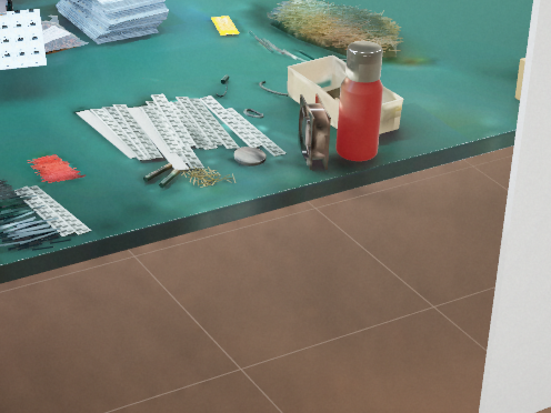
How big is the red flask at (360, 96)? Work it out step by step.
True size ≈ 25.5 cm
Endpoints: (356, 160), (365, 41)
Apparent size = √((365 − 356)² + (160 − 41)²) = 119 px
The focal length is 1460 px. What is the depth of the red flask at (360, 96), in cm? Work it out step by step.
Depth = focal length × true size ÷ apparent size = 1460 × 25.5 ÷ 119 = 312.9 cm
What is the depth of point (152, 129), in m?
3.16
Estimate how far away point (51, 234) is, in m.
2.75
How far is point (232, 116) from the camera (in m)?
3.24
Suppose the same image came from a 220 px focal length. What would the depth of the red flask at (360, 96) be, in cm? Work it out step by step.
Depth = focal length × true size ÷ apparent size = 220 × 25.5 ÷ 119 = 47.1 cm
